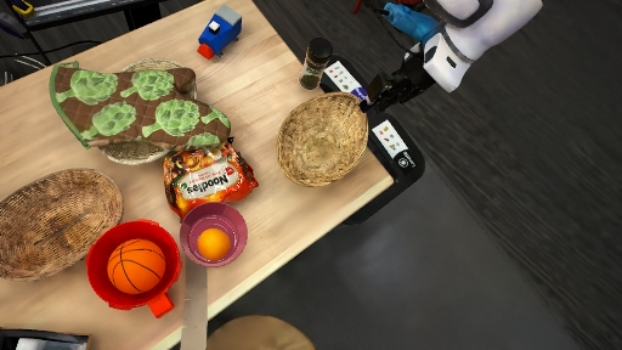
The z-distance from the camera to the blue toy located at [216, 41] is 87.0 centimeters.
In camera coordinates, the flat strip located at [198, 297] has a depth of 73.7 centimeters.
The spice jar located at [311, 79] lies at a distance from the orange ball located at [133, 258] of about 50.0 centimeters.
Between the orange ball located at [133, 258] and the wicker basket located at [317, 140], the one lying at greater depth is the wicker basket.
